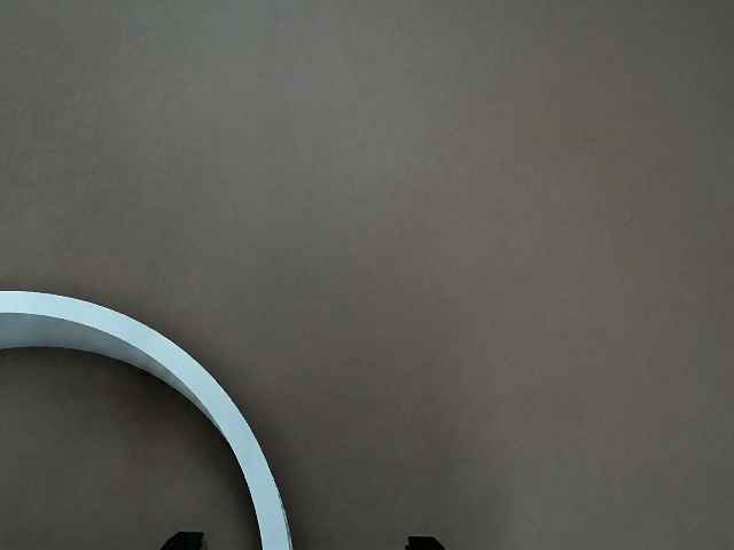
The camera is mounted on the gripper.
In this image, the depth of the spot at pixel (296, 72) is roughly 279mm.
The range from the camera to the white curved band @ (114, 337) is 207mm.
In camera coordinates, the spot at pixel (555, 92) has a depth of 280mm.
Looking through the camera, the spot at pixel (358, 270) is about 247mm away.
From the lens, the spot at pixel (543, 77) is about 283mm away.
